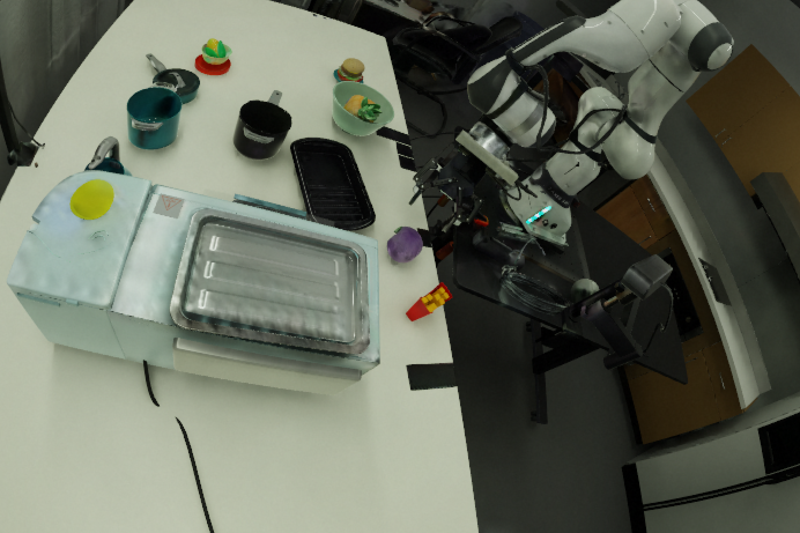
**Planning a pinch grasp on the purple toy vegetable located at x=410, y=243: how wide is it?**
7.6 centimetres

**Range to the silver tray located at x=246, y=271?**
44.4 centimetres

